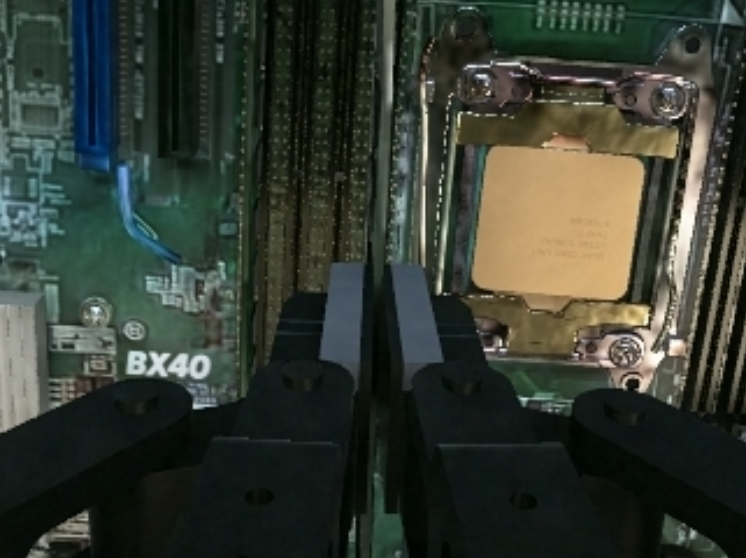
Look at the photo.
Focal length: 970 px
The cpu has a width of 1.7 in.
